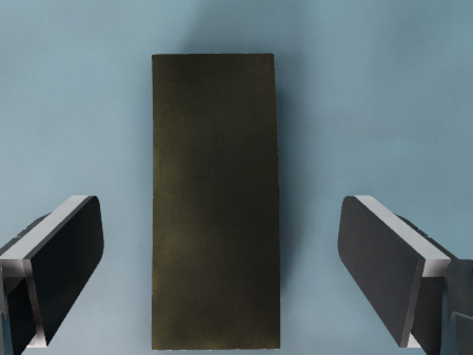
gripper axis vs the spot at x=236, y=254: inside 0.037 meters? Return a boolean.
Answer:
true
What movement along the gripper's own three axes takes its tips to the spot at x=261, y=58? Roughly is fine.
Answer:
right: 0.02 meters, up: 0.05 meters, forward: 0.03 meters
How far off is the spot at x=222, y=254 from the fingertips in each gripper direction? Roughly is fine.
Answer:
right: 0.00 meters, down: 0.02 meters, forward: 0.01 meters
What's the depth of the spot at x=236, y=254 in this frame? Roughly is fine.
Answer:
about 0.12 meters
